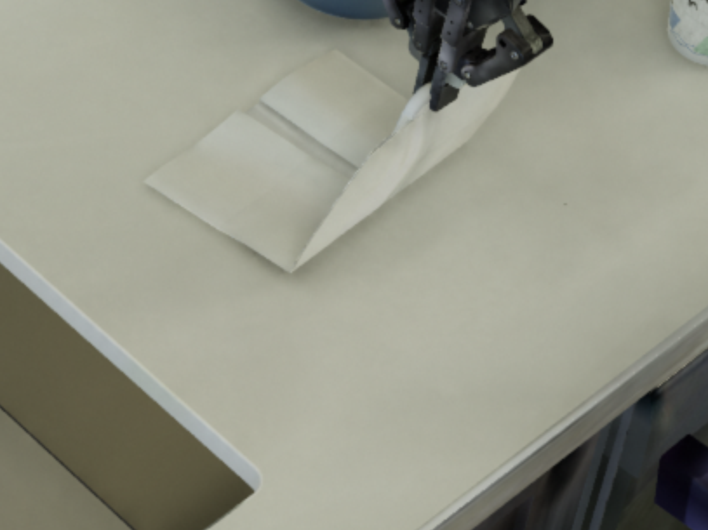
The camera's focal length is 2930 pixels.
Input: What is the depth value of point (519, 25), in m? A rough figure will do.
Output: 1.7 m.
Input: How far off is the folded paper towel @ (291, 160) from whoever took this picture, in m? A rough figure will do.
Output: 1.9 m.
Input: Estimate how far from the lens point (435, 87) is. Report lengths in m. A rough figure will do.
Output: 1.7 m.
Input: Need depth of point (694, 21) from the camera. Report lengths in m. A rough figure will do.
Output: 2.0 m.
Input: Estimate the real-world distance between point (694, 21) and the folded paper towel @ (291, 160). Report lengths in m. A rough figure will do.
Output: 0.3 m.
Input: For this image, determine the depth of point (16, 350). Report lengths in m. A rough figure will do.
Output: 1.9 m.
